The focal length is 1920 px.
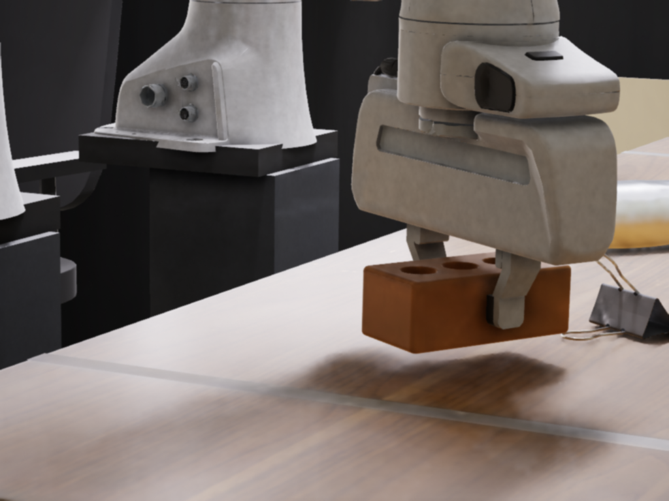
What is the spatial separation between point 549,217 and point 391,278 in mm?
106

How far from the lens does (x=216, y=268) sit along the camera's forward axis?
1.875 metres

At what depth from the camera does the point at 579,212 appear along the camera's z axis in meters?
0.990

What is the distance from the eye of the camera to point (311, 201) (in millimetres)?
1906

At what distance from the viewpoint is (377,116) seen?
111.8cm

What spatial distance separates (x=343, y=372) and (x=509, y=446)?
0.163m

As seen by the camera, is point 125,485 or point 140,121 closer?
point 125,485

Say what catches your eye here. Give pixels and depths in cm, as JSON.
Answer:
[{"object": "binder clip", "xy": [626, 318], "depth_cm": 117.2}]

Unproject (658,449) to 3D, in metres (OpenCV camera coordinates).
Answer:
(0.157, 0.097, 0.934)

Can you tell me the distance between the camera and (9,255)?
1454 mm

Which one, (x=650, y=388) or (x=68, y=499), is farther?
(x=650, y=388)

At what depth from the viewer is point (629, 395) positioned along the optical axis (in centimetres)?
103.3

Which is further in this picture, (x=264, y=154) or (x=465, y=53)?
(x=264, y=154)

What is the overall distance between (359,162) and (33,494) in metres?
0.360

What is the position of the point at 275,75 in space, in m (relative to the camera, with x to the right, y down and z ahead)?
(-0.057, -0.169, 1.858)

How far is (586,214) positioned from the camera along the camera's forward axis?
0.992 m

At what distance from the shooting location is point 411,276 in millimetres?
1048

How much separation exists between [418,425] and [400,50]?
214 mm
